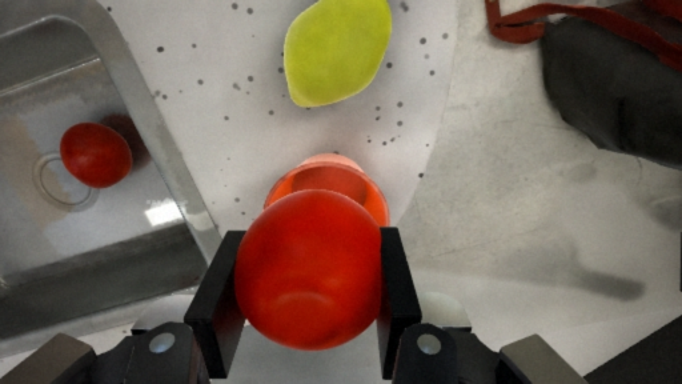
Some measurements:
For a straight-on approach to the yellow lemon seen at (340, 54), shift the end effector 1 cm right and 5 cm up.
